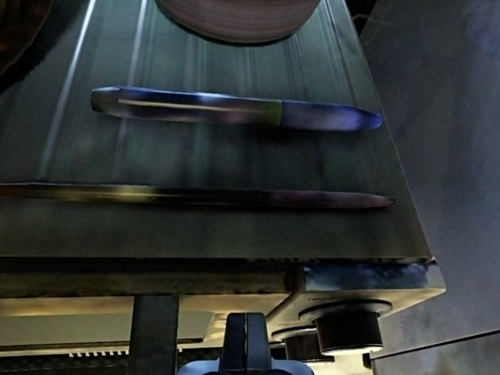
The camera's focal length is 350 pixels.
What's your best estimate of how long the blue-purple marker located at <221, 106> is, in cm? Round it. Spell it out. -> Ten centimetres
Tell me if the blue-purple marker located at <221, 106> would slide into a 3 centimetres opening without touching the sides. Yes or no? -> Yes
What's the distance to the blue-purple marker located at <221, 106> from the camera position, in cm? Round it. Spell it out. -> Sixteen centimetres
